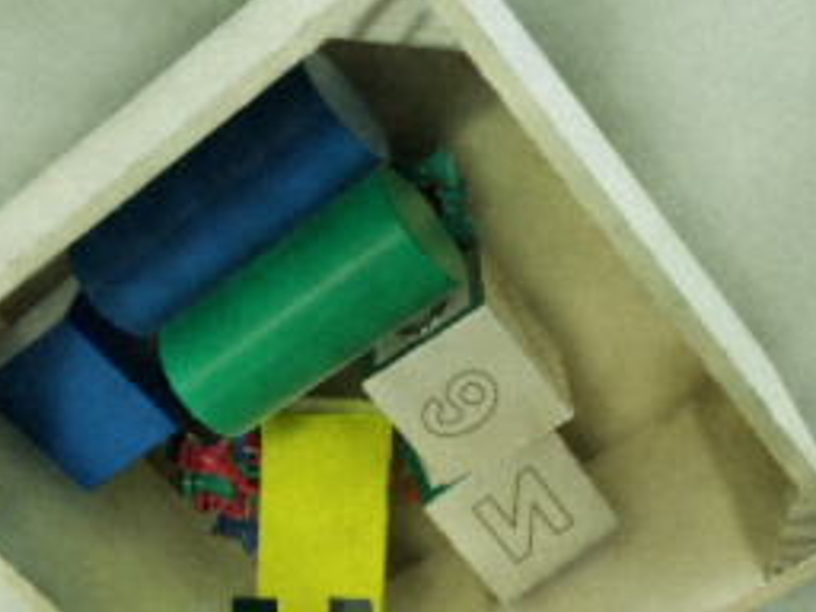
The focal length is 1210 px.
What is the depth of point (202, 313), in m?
0.235
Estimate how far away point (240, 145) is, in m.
0.219
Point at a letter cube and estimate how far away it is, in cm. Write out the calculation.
Location: (511, 543)
Edges: (443, 530), (566, 443)
Span in pixels = √((566 - 443)² + (530 - 443)²) = 151 px
Real span ≈ 3.0 cm
Distance from the camera = focal length · real span / span in pixels = 1210 · 3.0 / 151 = 24.0 cm
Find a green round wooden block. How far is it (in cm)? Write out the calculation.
Location: (368, 269)
Edges: (177, 395), (436, 217)
Span in pixels = √((436 - 177)² + (395 - 217)²) = 314 px
Real span ≈ 6.0 cm
Distance from the camera = focal length · real span / span in pixels = 1210 · 6.0 / 314 = 23.1 cm
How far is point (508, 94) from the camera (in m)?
0.176
